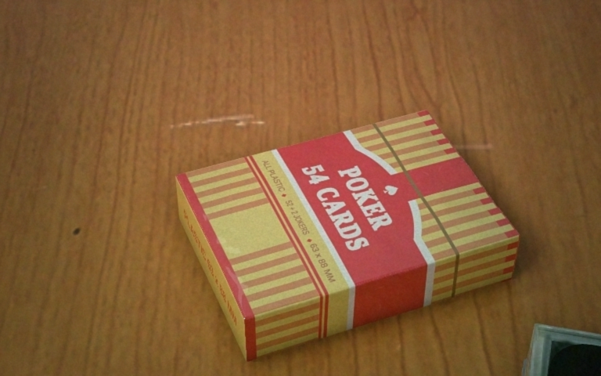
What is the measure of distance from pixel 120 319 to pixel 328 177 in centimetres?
8.0

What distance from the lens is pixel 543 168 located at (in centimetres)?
43.7

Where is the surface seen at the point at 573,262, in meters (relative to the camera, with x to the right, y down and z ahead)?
(0.089, 0.024, 0.405)

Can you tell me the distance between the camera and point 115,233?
413mm

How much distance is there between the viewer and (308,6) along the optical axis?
504 millimetres

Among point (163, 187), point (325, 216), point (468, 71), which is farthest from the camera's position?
point (468, 71)

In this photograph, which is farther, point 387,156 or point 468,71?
point 468,71

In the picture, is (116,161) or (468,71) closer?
(116,161)

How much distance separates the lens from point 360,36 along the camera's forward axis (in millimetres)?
491

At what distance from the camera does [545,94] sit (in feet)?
1.530

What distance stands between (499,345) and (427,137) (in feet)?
0.253

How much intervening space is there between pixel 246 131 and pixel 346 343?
10.3 centimetres

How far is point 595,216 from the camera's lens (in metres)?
0.421

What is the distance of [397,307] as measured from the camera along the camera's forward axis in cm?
38.6

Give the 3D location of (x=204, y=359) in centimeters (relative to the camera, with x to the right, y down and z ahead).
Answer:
(-2.9, 5.2, 37.6)

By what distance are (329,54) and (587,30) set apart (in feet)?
0.340

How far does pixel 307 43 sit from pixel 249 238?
0.127m

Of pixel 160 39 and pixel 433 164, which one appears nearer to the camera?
pixel 433 164

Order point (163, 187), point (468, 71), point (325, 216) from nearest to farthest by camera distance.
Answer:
1. point (325, 216)
2. point (163, 187)
3. point (468, 71)

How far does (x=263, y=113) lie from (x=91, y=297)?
0.103m

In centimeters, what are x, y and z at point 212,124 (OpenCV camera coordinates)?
(-3.2, -2.3, 45.2)

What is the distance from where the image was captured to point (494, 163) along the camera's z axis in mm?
439

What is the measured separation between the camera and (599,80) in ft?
1.550
